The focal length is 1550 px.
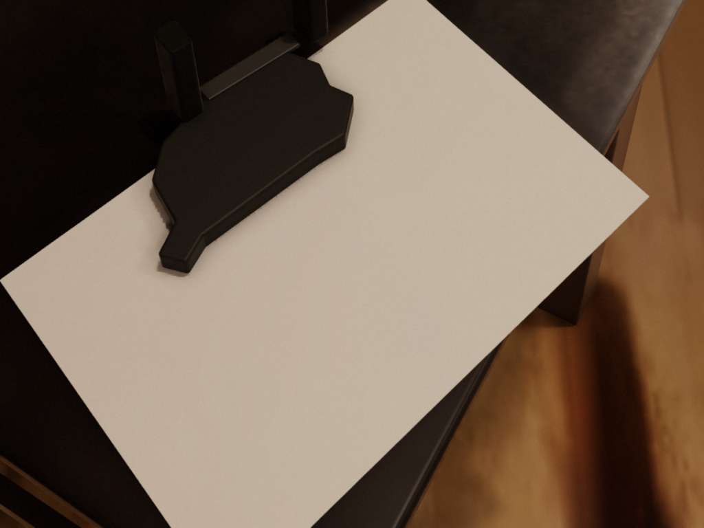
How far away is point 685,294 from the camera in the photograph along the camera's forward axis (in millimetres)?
1340

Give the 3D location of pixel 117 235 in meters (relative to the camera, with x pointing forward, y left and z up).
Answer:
(0.860, 0.130, 0.016)

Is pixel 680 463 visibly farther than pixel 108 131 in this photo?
Yes

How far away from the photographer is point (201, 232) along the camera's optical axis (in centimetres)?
84.1

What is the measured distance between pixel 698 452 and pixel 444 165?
508mm

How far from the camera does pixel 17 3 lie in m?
0.933

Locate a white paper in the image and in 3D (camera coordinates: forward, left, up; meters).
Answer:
(328, 283), at (0.845, 0.013, -0.011)

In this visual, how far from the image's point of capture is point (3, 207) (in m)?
0.870

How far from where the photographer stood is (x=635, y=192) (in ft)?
2.852

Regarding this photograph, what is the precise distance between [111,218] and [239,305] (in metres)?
0.091

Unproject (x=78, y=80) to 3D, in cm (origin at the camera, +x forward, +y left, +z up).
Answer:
(90.8, 16.1, 10.7)

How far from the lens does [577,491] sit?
1.262m

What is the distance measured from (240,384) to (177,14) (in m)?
0.244

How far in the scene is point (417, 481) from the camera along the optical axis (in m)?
0.797

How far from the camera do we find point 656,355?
131.5cm

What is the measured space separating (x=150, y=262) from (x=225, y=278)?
0.140ft

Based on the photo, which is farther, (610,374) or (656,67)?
(656,67)

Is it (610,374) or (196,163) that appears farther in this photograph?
(610,374)
